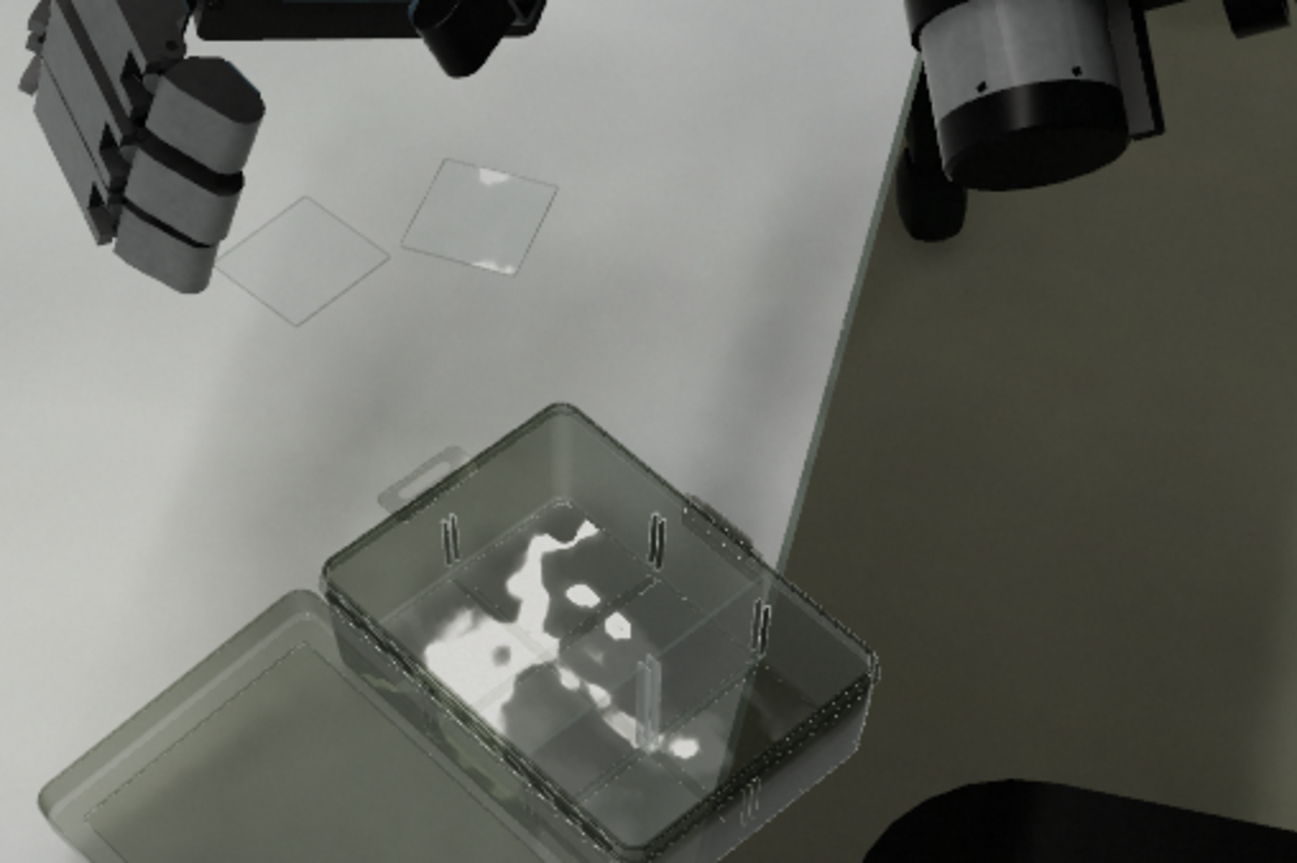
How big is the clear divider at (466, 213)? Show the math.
Physical size: about 4.8 cm
Opposite edges: (421, 202), (538, 232)
Size in pixels = sqrt((538 - 421)^2 + (232 - 202)^2) = 121 px
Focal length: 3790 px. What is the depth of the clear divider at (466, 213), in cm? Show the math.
Distance = focal length * physical size / size in pixels = 3790 * 4.8 / 121 = 150.3 cm
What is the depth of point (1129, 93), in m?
1.306
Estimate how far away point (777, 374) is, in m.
1.413
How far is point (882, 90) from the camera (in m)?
1.516
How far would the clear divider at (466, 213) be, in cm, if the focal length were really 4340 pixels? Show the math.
Distance = focal length * physical size / size in pixels = 4340 * 4.8 / 121 = 172.2 cm
